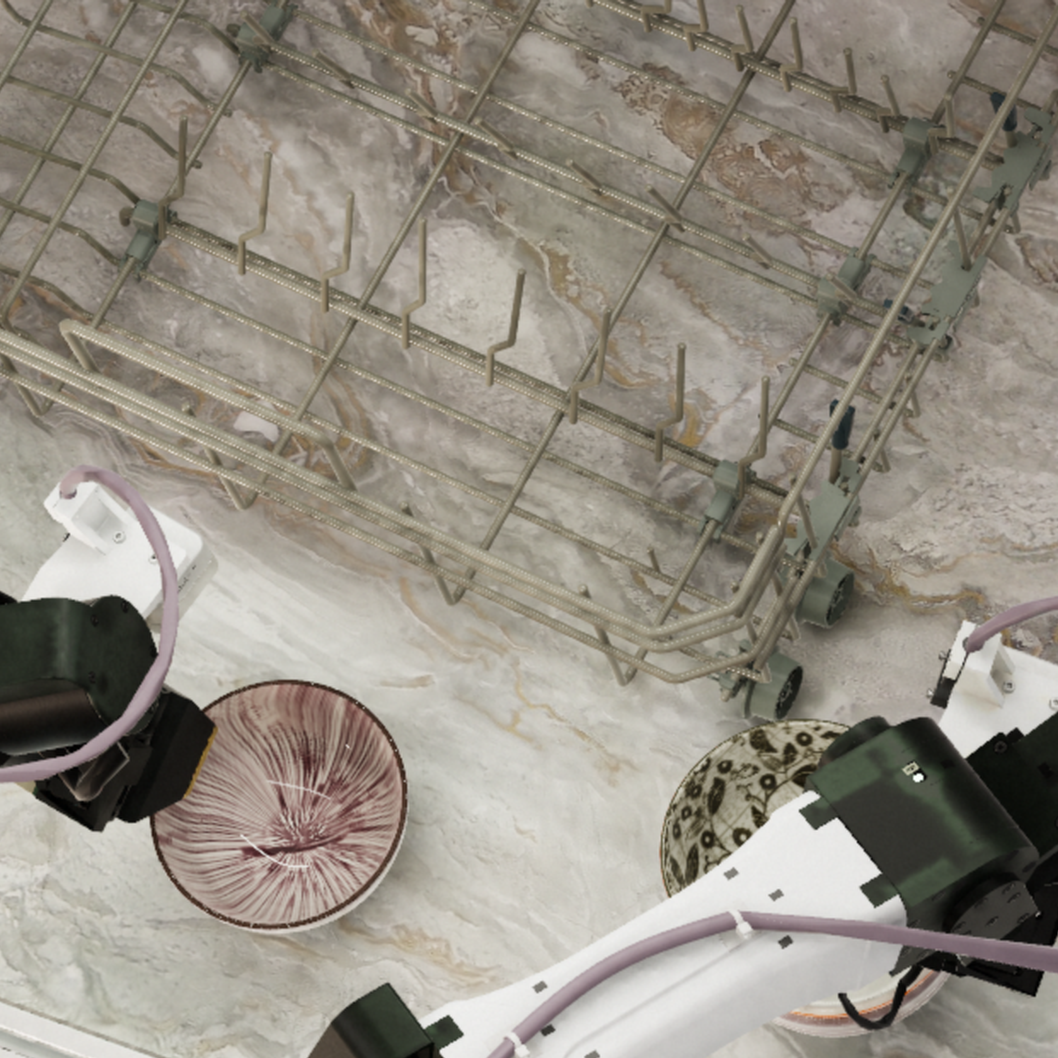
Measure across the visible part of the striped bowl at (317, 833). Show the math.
Actual size ~ 11.3 cm
Opposite edges: (231, 925), (342, 692)
Apparent size = sqrt((342 - 231)**2 + (925 - 692)**2) = 258 px
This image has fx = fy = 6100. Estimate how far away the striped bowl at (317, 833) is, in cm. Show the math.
Depth = focal length * actual size / apparent size = 6100 * 11.3 / 258 = 267.2 cm
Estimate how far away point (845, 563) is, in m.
2.712
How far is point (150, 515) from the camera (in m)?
2.471
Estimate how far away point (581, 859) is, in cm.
268.1
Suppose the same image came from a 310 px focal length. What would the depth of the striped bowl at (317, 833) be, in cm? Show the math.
Depth = focal length * actual size / apparent size = 310 * 11.3 / 258 = 13.6 cm
